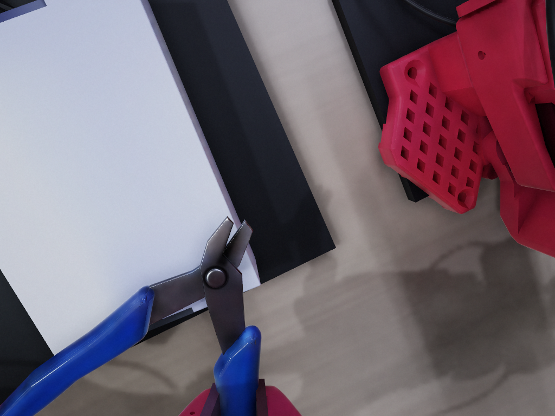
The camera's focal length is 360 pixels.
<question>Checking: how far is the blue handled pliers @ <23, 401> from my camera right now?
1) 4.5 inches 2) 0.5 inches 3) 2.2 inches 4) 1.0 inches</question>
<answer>1</answer>
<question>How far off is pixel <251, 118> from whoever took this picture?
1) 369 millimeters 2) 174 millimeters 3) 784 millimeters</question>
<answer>2</answer>
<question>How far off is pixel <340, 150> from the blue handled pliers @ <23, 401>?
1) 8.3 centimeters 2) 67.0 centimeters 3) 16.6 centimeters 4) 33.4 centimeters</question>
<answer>3</answer>
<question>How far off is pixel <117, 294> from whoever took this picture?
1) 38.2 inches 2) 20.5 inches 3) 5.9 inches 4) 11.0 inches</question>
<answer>3</answer>
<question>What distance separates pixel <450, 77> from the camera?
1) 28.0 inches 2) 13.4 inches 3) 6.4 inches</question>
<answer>3</answer>
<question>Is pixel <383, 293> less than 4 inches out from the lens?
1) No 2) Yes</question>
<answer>1</answer>
